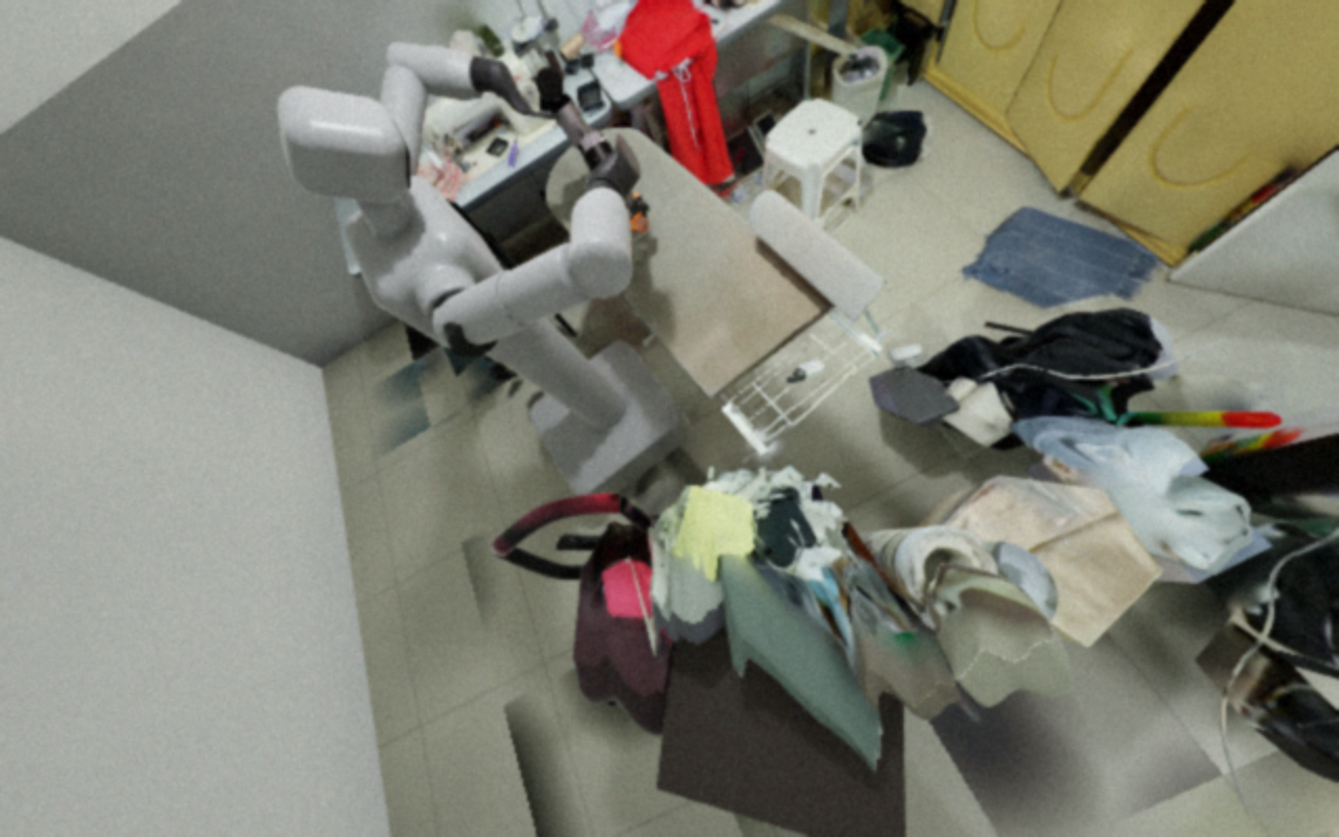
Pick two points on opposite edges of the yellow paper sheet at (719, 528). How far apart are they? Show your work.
Actual size ≈ 16.7 cm
Opposite edges: (706, 575), (729, 494)
Apparent size = √((729 - 706)² + (575 - 494)²) = 84 px
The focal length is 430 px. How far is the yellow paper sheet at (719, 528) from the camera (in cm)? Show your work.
Depth = focal length × actual size / apparent size = 430 × 16.7 / 84 = 85.5 cm
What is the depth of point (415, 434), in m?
2.237
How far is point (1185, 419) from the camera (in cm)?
117.9
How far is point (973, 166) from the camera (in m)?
1.886
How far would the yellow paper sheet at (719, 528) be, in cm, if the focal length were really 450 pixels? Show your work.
Depth = focal length × actual size / apparent size = 450 × 16.7 / 84 = 89.5 cm
